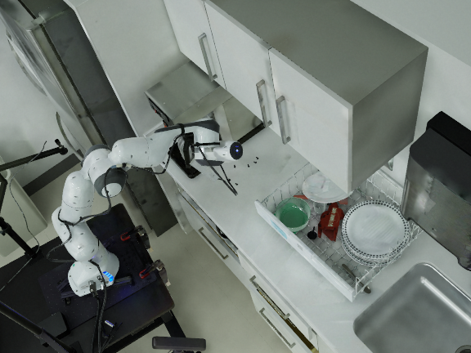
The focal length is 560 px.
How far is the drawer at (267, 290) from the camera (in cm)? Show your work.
Real size ≈ 46.1 cm
Edges: (239, 260), (312, 338)
Apparent size = √((312 - 239)² + (338 - 260)²) = 107 px
Distance from the camera = focal length × real size / apparent size = 560 × 46.1 / 107 = 241.3 cm
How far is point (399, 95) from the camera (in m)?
1.697
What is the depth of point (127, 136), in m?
2.729
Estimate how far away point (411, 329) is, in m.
2.224
